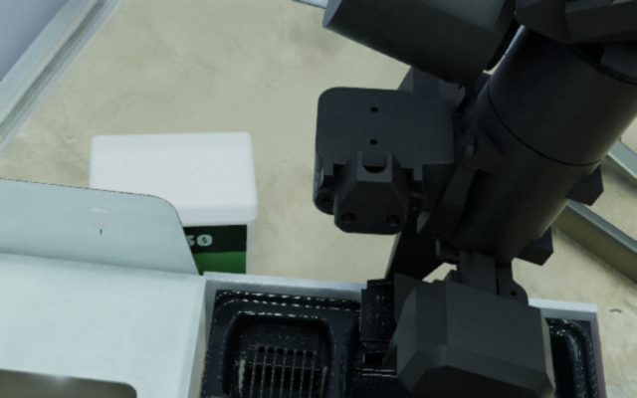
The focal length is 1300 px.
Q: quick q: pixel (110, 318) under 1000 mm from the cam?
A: yep
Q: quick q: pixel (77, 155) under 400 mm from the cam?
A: nope
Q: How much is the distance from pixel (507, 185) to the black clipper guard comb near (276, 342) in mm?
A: 193 mm
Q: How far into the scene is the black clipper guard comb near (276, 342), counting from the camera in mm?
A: 673 mm
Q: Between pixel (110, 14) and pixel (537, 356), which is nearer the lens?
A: pixel (537, 356)
